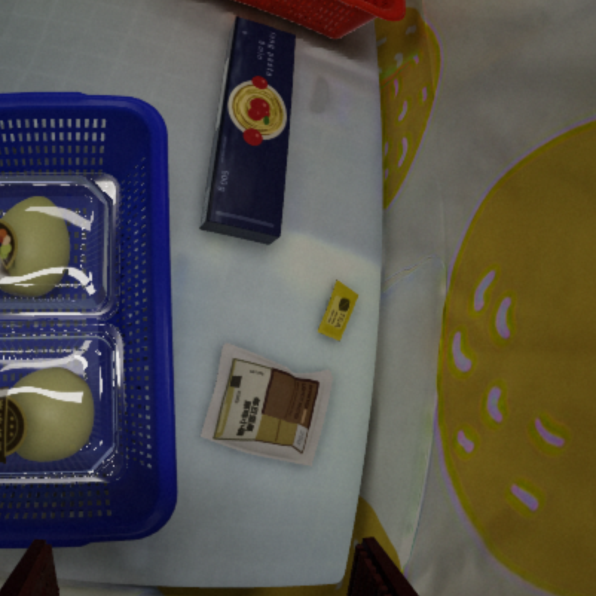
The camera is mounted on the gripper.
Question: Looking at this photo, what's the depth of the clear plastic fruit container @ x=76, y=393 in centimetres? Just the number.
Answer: 32.3

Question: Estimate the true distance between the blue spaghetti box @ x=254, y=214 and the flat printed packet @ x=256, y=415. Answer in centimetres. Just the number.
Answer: 19.3

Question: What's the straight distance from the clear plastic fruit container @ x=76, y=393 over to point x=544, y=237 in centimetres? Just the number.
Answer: 37.7

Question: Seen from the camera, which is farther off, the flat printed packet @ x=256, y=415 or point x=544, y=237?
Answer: flat printed packet @ x=256, y=415

